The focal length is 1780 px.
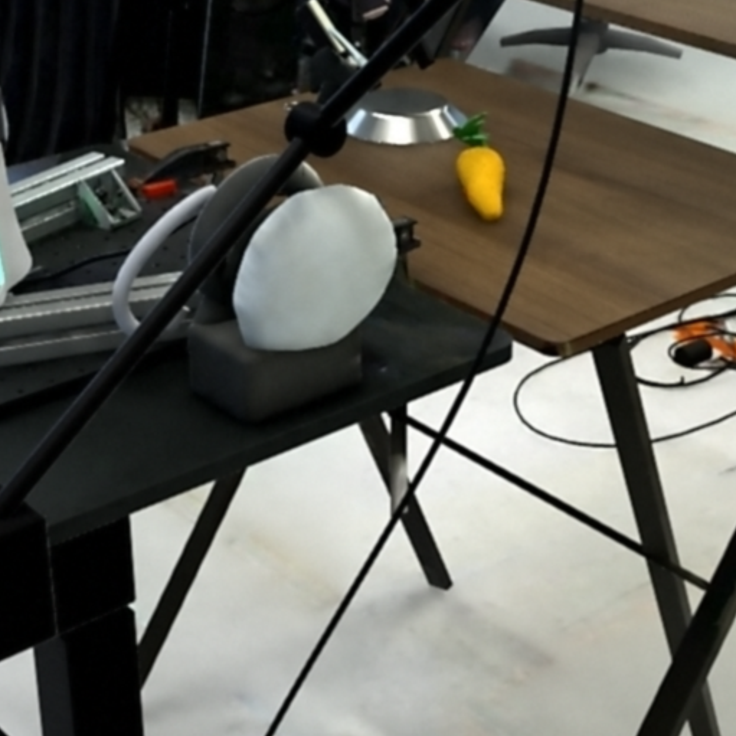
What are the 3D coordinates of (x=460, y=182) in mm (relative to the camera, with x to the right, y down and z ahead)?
(89, -179, 1706)

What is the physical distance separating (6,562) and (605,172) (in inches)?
33.26

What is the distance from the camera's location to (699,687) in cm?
163.3

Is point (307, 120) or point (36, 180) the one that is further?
point (36, 180)

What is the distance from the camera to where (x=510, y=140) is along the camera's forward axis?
1.811 metres

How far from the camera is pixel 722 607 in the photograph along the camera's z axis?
1.629 m

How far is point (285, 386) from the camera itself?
1266 millimetres

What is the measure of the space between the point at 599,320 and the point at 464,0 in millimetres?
751

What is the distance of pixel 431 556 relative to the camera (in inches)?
90.04

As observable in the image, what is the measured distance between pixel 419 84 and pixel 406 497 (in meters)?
1.075

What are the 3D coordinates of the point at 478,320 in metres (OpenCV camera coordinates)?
(0.088, -0.038, 1.415)

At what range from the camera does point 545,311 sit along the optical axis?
1442 millimetres

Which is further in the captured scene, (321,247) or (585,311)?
(585,311)

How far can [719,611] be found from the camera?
1629 mm

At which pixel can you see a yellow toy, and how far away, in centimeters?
(483,182), 163.4 centimeters

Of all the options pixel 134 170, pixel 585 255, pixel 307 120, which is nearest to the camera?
pixel 307 120

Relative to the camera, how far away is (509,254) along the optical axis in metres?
1.548

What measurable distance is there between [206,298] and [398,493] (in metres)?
0.381
